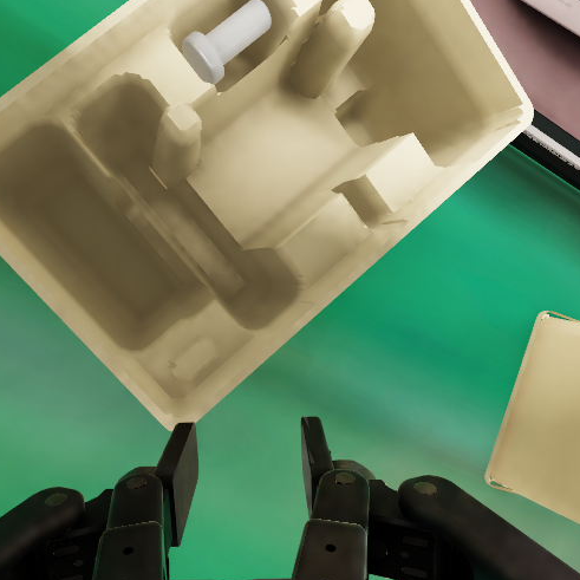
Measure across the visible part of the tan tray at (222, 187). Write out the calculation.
Real size ≈ 14.1 cm
Opposite edges: (128, 0), (368, 269)
Apparent size = sqrt((368 - 128)^2 + (269 - 0)^2) = 361 px
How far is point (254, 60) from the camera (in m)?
0.239
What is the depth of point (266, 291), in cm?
25.9
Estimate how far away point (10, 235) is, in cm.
18.0
